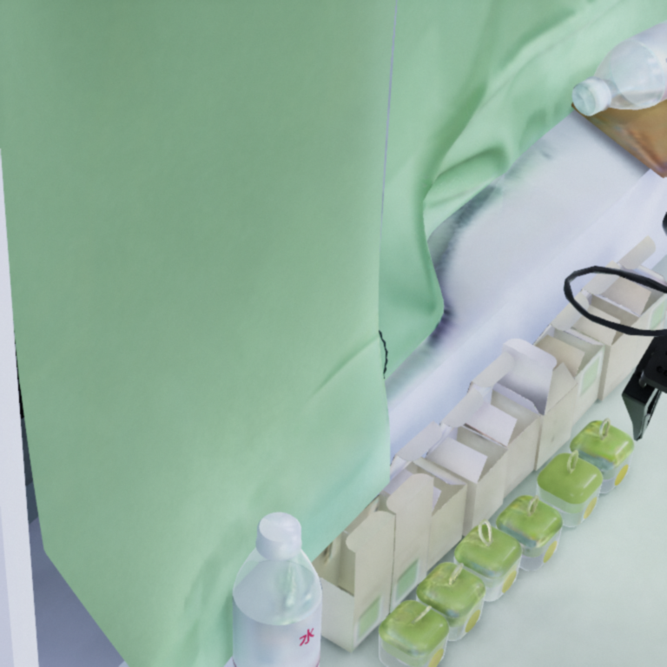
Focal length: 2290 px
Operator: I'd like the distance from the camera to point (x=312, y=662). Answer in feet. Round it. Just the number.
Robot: 5
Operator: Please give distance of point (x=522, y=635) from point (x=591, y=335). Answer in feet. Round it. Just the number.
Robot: 1
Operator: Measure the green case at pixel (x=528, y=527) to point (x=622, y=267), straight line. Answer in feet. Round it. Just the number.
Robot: 1
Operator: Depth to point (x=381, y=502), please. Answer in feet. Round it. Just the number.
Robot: 6
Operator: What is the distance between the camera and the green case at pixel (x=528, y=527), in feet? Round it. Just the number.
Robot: 6
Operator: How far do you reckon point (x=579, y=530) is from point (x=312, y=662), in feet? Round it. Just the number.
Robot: 1
